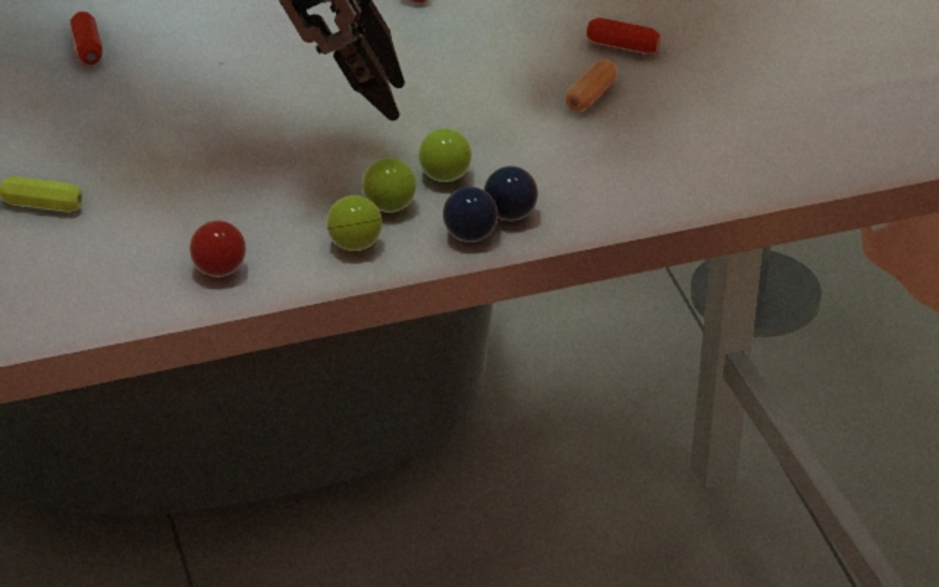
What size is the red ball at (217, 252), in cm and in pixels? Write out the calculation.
Physical size ≈ 3.5 cm
Edges: (217, 220), (217, 277)
Size in the image = 277 - 220 = 57 px
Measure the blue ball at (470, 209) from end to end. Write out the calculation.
Physical size ≈ 3.4 cm
Edges: (470, 186), (470, 242)
Size in the image = 242 - 186 = 56 px
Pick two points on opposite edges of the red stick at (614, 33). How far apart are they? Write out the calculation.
Physical size ≈ 5.2 cm
Edges: (586, 28), (659, 43)
Size in the image = √((659 - 586)² + (43 - 28)²) = 75 px
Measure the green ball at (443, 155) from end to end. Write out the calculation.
Physical size ≈ 3.4 cm
Edges: (425, 174), (463, 136)
Size in the image = √((463 - 425)² + (174 - 136)²) = 54 px
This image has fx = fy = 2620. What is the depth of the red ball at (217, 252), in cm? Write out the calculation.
Depth = focal length × physical size / size in the image = 2620 × 3.5 / 57 = 160.9 cm
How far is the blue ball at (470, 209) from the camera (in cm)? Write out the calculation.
Depth = focal length × physical size / size in the image = 2620 × 3.4 / 56 = 159.1 cm
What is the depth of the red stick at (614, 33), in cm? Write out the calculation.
Depth = focal length × physical size / size in the image = 2620 × 5.2 / 75 = 181.7 cm
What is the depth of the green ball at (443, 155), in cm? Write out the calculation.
Depth = focal length × physical size / size in the image = 2620 × 3.4 / 54 = 165.0 cm
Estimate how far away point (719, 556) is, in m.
2.492
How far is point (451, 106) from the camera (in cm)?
176.2
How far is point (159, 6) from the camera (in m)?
1.855
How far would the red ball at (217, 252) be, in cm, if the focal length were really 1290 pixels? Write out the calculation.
Depth = focal length × physical size / size in the image = 1290 × 3.5 / 57 = 79.2 cm
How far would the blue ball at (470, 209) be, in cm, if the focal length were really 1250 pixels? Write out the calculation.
Depth = focal length × physical size / size in the image = 1250 × 3.4 / 56 = 75.9 cm
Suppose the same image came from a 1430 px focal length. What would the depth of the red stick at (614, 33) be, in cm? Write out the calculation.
Depth = focal length × physical size / size in the image = 1430 × 5.2 / 75 = 99.1 cm
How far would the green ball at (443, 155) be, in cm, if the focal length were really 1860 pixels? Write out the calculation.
Depth = focal length × physical size / size in the image = 1860 × 3.4 / 54 = 117.1 cm
